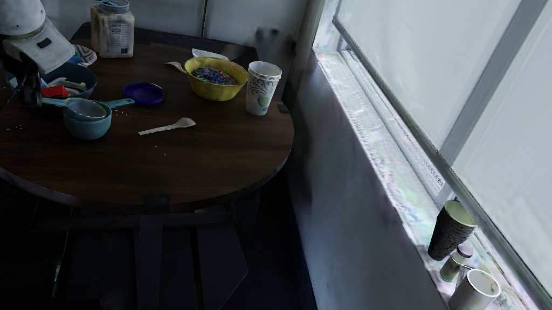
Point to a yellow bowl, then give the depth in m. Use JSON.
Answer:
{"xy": [212, 89], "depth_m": 1.068}

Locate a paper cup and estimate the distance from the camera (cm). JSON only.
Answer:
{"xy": [267, 71], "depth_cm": 110.8}

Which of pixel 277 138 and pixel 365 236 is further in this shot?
pixel 365 236

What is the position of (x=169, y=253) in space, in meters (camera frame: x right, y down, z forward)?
(-0.316, 0.292, 1.213)

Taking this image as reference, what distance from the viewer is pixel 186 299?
110.2 centimetres

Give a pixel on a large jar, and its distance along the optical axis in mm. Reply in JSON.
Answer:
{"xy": [111, 30], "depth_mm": 1130}

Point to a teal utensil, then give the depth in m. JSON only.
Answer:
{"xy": [78, 110], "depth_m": 0.870}

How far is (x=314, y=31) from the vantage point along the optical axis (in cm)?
222.9

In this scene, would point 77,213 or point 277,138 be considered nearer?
point 277,138

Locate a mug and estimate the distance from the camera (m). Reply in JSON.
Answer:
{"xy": [486, 288], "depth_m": 0.938}

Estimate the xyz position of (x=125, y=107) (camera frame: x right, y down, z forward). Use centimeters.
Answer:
(-36.6, -11.6, 99.1)

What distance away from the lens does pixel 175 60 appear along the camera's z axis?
4.180 feet

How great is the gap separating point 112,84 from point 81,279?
1.708 feet

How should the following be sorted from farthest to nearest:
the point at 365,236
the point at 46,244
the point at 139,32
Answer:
1. the point at 139,32
2. the point at 46,244
3. the point at 365,236

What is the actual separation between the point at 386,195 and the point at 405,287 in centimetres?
28.3

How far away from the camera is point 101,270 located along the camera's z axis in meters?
1.113

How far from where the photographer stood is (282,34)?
2.531 metres

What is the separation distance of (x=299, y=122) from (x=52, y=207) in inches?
50.76

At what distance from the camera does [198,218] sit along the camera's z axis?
133.8 centimetres

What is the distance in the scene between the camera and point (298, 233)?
207.8 centimetres

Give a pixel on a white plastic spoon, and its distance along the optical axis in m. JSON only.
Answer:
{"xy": [181, 123], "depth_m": 0.989}

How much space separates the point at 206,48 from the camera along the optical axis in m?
2.219

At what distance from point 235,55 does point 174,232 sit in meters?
1.254
